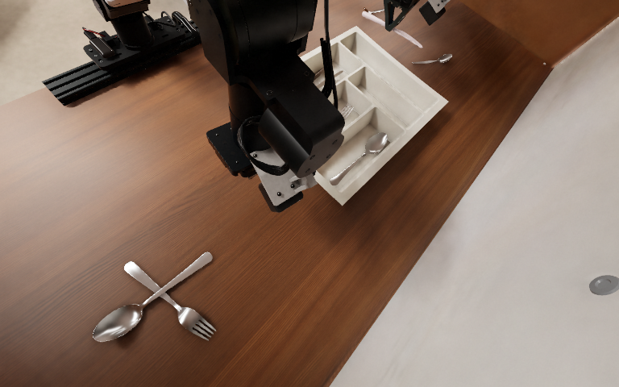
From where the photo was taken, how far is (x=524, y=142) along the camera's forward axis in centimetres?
56.7

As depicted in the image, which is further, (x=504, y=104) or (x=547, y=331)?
(x=504, y=104)

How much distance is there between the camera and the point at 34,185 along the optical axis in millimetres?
454

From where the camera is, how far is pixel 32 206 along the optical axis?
1.447ft

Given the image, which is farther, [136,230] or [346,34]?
[346,34]

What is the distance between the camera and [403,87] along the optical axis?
0.70m

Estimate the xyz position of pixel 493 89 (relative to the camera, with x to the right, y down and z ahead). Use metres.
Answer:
(0.578, -0.327, 0.796)

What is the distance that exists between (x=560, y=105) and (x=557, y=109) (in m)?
0.01

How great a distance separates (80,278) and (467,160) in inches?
33.57

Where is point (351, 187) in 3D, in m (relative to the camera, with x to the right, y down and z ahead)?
(0.085, -0.012, 0.510)

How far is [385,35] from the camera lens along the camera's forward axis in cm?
80.3

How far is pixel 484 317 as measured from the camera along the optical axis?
0.867 feet

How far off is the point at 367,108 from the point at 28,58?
74.44 inches

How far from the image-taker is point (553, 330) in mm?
198

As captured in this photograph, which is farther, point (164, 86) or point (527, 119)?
point (527, 119)

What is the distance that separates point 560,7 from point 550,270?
1030 millimetres

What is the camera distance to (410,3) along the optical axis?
1.733 ft
